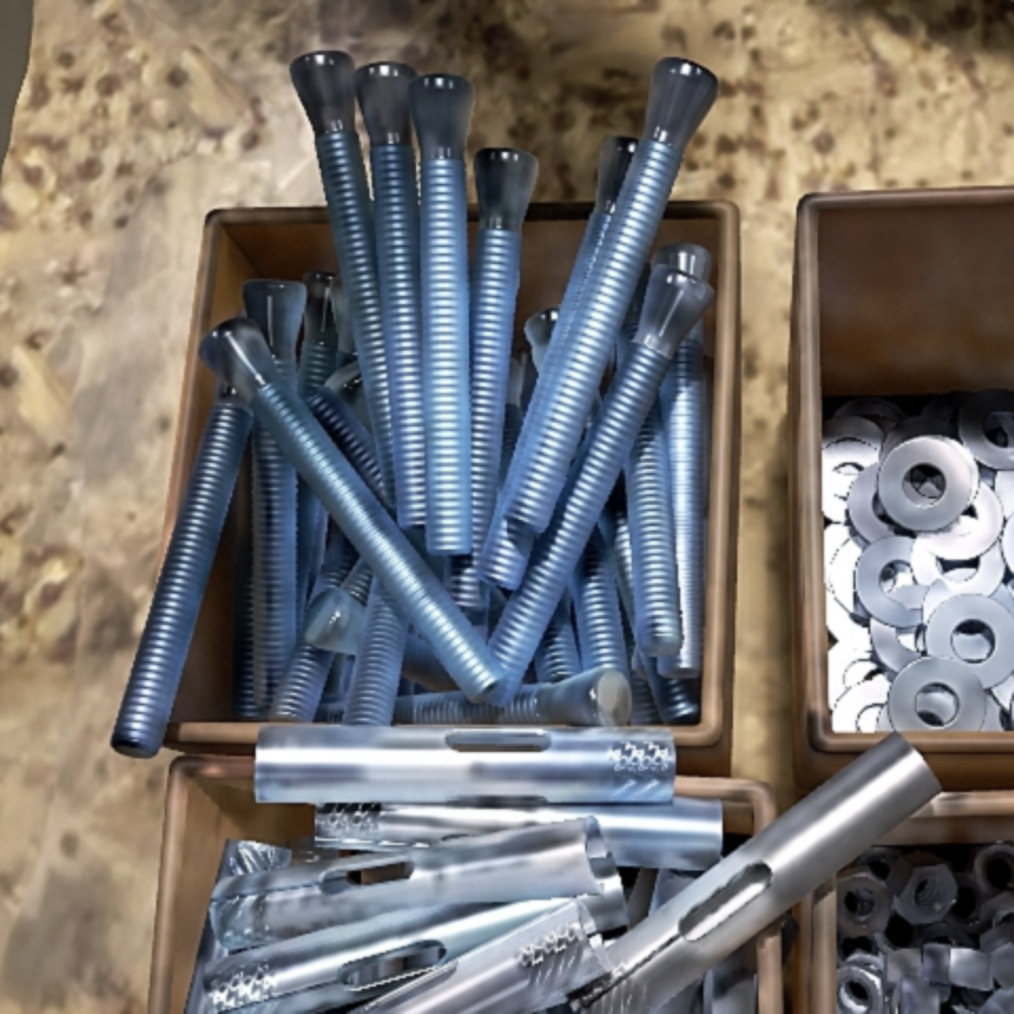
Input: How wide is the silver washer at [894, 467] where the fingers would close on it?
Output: 24 mm, roughly.
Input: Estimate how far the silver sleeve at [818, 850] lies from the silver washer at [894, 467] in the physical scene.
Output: Best guess: 142 mm.
